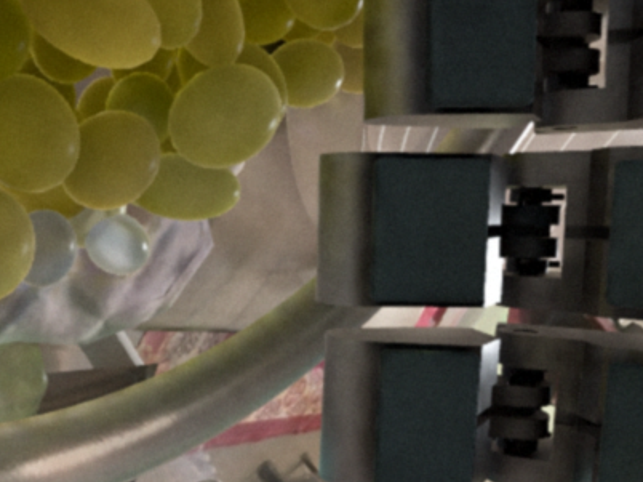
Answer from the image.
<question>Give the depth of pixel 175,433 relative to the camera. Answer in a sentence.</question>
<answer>The camera's distance to pixel 175,433 comes out to 0.136 metres.</answer>
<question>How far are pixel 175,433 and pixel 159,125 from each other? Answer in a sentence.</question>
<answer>The distance of pixel 175,433 from pixel 159,125 is about 0.064 metres.</answer>
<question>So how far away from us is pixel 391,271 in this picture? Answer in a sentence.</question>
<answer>Pixel 391,271 appears at a camera distance of 0.106 metres.</answer>
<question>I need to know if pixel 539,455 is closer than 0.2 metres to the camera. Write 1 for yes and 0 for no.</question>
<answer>1</answer>
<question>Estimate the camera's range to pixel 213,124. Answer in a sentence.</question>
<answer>Pixel 213,124 sits 0.134 metres from the camera.</answer>
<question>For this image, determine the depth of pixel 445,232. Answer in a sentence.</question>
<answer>The depth of pixel 445,232 is 0.106 metres.</answer>
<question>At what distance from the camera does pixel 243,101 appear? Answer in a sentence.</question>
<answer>The depth of pixel 243,101 is 0.136 metres.</answer>
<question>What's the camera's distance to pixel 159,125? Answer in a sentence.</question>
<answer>The camera is separated from pixel 159,125 by 0.140 metres.</answer>
